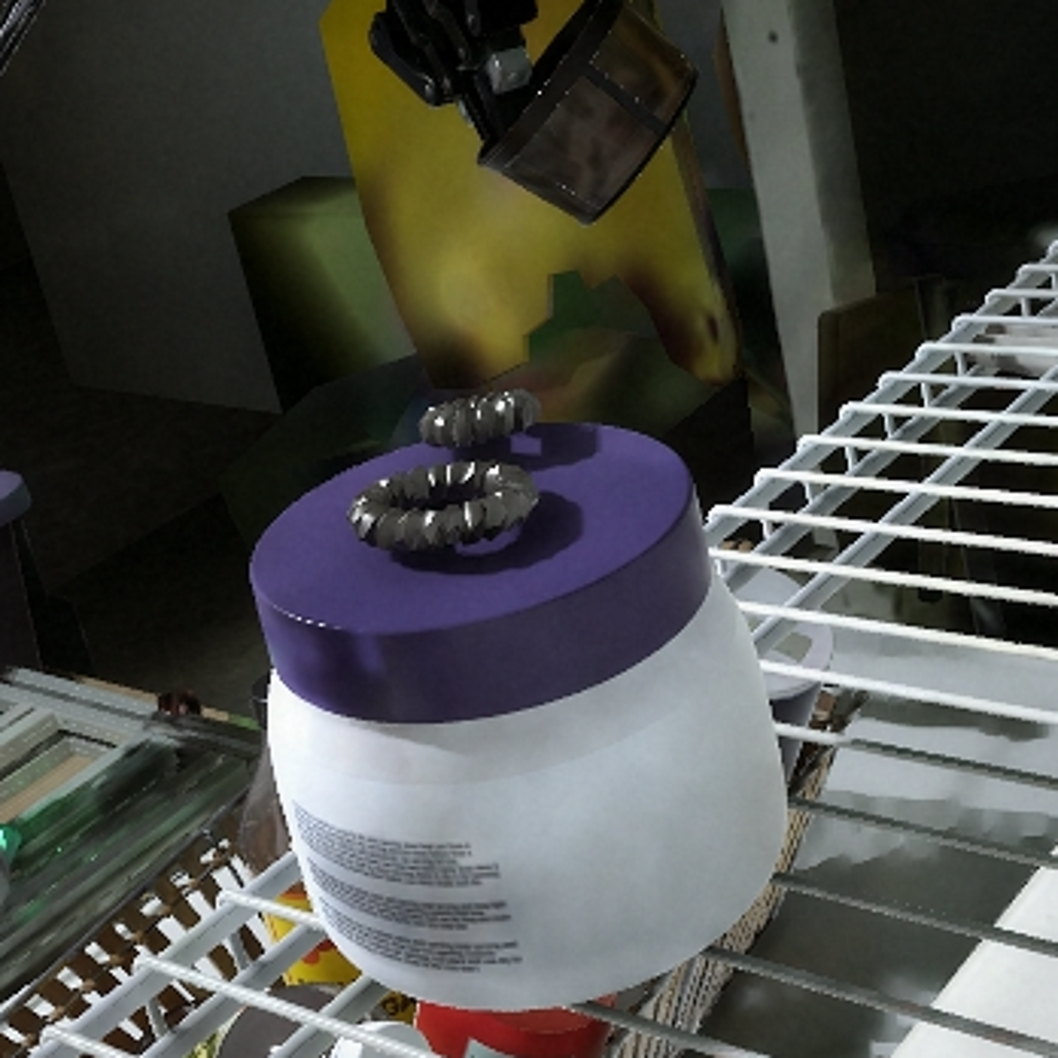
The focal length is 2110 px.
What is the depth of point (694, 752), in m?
0.399
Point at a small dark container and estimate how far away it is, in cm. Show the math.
Pixel: (603, 120)
Opposite edges: (532, 192), (656, 26)
Apparent size = sqrt((656 - 532)^2 + (192 - 26)^2) = 207 px
True size: about 8.0 cm
Depth = focal length * true size / apparent size = 2110 * 8.0 / 207 = 81.5 cm
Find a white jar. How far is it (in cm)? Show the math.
Pixel: (530, 898)
Opposite edges: (301, 868), (780, 752)
Apparent size = sqrt((780 - 301)^2 + (868 - 752)^2) = 493 px
True size: about 9.8 cm
Depth = focal length * true size / apparent size = 2110 * 9.8 / 493 = 41.9 cm
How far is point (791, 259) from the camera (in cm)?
245.3
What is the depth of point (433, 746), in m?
0.387
